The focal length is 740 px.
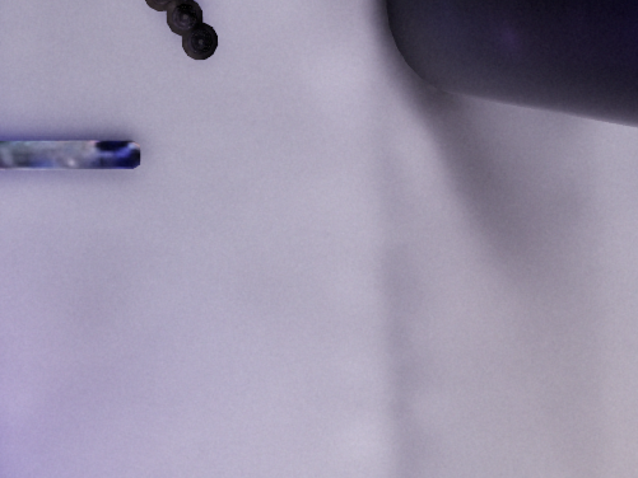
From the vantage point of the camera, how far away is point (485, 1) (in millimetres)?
170

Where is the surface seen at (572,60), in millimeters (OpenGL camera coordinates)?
(47, 34, -150)

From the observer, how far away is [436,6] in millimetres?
191

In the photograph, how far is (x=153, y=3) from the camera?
0.656 ft

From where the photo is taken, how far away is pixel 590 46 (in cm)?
14.3

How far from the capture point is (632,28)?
131 millimetres

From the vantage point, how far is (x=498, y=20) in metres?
0.167

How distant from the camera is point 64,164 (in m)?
0.197

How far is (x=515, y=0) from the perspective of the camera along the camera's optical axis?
0.159 meters

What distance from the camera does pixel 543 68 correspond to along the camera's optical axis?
162 mm
